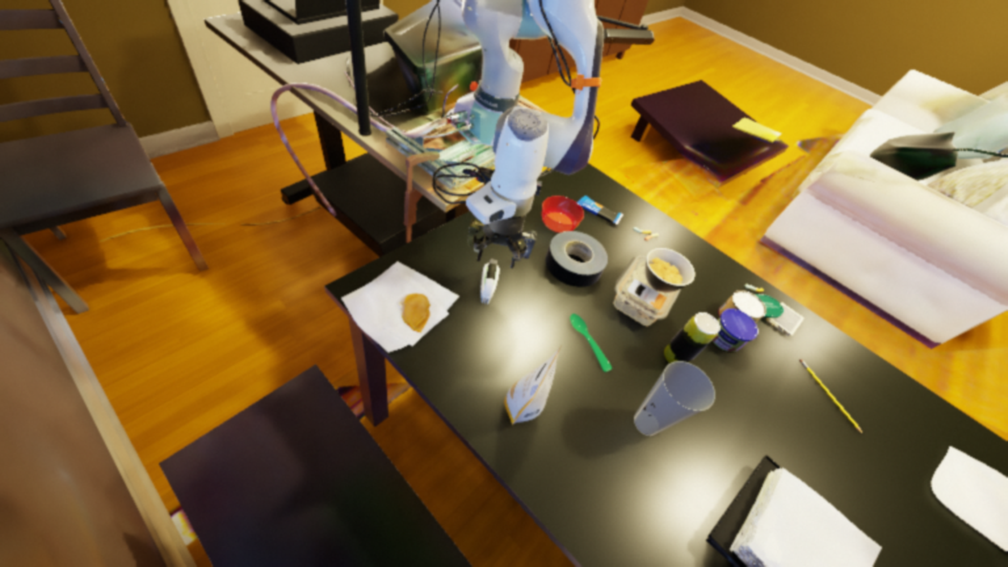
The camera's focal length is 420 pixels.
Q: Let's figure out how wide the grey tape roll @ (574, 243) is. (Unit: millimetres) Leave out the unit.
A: 147
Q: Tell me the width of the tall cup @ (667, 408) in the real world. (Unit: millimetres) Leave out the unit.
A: 88
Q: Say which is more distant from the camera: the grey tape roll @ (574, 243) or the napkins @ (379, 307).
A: grey tape roll
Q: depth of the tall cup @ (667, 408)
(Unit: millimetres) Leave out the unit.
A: 747
